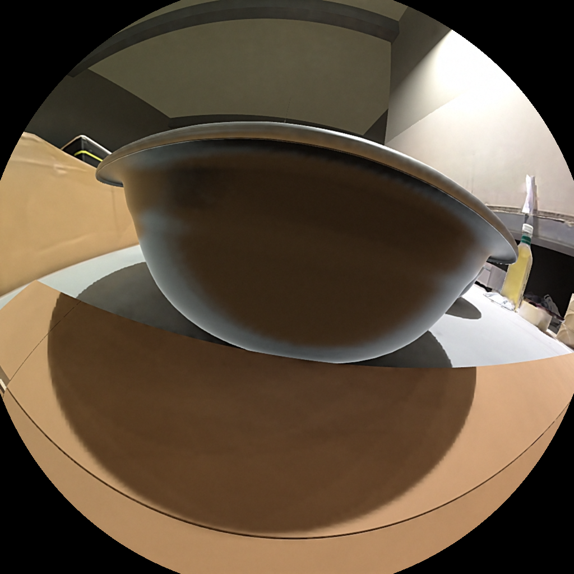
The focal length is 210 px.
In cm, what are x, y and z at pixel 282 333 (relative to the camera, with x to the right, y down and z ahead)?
(-0.1, 1.3, 5.9)

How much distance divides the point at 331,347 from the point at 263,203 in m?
0.046

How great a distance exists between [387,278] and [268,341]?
0.039m

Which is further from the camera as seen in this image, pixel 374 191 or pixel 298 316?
pixel 298 316

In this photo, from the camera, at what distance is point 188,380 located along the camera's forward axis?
0.048 metres

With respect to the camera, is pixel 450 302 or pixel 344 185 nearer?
pixel 344 185

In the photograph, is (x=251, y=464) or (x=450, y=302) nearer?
(x=251, y=464)

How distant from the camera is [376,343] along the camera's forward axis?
0.063 meters

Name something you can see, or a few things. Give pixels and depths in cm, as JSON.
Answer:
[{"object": "empty metal bowl", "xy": [324, 254], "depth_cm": 4.2}]

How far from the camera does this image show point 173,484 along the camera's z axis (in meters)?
0.025

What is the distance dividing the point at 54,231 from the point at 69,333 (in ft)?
0.552

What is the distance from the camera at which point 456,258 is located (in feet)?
0.138

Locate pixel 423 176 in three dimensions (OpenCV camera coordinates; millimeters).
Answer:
(17, -14, 20)

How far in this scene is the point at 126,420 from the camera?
33 millimetres

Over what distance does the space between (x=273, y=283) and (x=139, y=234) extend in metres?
0.060

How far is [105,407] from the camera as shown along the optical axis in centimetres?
3.3

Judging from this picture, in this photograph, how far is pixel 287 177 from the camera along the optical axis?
0.033 metres

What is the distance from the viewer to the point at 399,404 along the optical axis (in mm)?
51
